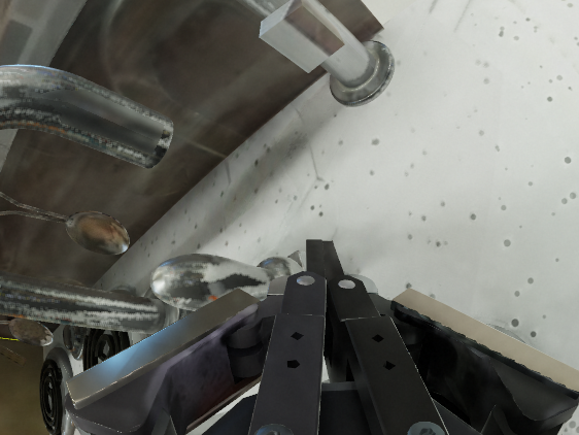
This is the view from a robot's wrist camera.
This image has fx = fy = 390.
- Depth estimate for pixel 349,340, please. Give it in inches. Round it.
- about 3 inches
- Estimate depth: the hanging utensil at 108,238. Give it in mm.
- about 220 millimetres
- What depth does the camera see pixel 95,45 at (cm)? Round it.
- about 18 centimetres
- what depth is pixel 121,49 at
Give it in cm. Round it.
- about 18 centimetres
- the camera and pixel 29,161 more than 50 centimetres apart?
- no
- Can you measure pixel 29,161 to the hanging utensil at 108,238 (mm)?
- about 86 millimetres
